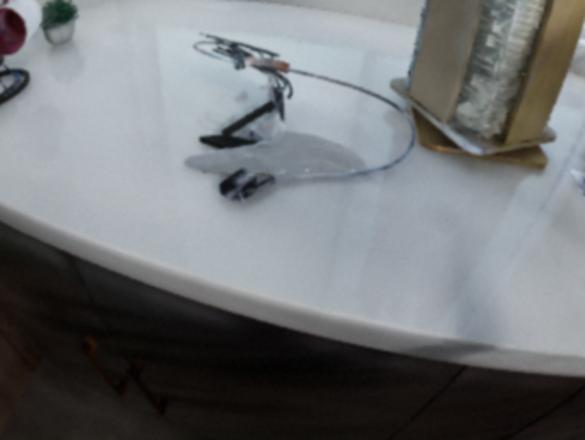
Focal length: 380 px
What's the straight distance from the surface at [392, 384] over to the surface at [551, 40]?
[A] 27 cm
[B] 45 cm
[B]
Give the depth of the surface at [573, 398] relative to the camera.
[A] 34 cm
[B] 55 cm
[A]
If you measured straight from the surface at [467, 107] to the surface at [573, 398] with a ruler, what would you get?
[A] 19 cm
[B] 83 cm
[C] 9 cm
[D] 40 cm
[D]
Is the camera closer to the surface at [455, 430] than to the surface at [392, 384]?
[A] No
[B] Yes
[A]
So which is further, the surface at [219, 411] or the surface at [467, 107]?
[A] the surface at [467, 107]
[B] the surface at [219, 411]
[B]
